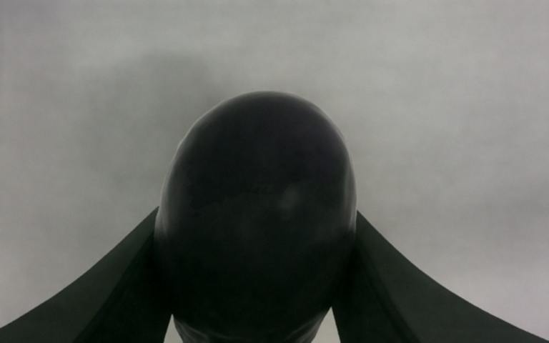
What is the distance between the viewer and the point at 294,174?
0.066 metres

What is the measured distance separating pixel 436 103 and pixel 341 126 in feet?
0.114

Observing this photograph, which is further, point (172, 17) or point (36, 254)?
point (36, 254)

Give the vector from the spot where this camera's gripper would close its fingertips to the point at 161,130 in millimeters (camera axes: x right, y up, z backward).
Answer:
(-36, 32, -34)

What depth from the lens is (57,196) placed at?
6.80 inches

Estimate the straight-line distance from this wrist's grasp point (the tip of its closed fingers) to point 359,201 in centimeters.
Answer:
7.2

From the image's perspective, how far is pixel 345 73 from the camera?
0.139 m

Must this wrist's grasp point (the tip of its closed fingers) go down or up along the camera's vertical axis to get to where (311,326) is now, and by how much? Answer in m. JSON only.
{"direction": "down", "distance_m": 0.019}

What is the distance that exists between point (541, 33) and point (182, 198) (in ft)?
0.420

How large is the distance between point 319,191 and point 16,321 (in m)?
0.054

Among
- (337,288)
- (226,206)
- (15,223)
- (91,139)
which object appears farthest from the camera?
(15,223)

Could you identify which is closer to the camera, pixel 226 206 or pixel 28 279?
pixel 226 206

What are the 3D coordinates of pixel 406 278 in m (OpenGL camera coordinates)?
(0.025, -0.020, -0.077)

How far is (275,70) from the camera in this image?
13.8cm

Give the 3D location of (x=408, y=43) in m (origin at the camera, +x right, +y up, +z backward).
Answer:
(0.044, 0.042, -0.132)

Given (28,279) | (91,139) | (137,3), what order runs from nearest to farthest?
(137,3) < (91,139) < (28,279)

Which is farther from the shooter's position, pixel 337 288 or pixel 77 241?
pixel 77 241

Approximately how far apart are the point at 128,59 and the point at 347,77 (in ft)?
0.244

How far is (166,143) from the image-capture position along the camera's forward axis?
156mm

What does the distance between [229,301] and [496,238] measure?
16.2cm

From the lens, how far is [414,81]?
14.1cm

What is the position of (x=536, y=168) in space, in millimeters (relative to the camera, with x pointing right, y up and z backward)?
(107, 1, -165)

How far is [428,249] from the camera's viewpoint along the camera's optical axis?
19.6cm

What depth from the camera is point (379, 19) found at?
0.418 feet

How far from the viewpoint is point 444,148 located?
0.521 ft

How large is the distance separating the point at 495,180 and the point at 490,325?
0.125 m

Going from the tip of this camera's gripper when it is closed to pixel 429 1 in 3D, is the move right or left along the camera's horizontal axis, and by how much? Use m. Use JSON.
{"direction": "right", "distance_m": 0.054}
